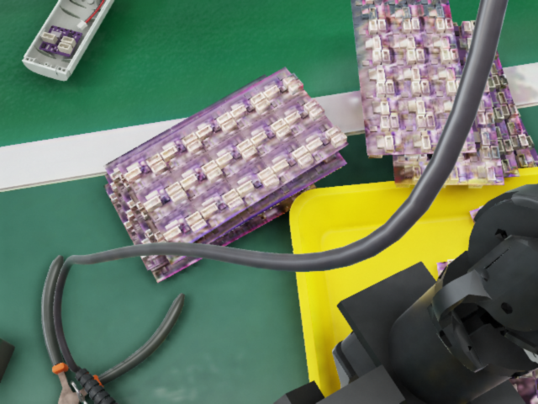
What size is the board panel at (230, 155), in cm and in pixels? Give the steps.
True span ≈ 14.4 cm
Edge pixels: (145, 209), (317, 101)
Span in pixels = √((317 - 145)² + (209 - 101)²) = 203 px
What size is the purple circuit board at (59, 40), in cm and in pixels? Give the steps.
True span ≈ 2.9 cm
Edge pixels: (42, 36), (76, 45)
Span in pixels = √((76 - 42)² + (45 - 36)²) = 35 px
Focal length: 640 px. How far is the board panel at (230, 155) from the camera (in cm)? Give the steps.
Depth = focal length × true span / span in pixels = 640 × 14.4 / 203 = 45.4 cm
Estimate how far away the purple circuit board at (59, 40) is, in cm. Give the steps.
Depth = focal length × true span / span in pixels = 640 × 2.9 / 35 = 53.0 cm
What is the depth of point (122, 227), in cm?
50.1
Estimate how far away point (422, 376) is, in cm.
32.2
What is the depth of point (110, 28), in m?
0.583
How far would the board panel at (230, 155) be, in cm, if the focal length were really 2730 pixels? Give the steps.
Depth = focal length × true span / span in pixels = 2730 × 14.4 / 203 = 193.7 cm
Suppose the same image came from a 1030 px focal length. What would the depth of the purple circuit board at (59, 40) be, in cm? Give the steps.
Depth = focal length × true span / span in pixels = 1030 × 2.9 / 35 = 85.3 cm
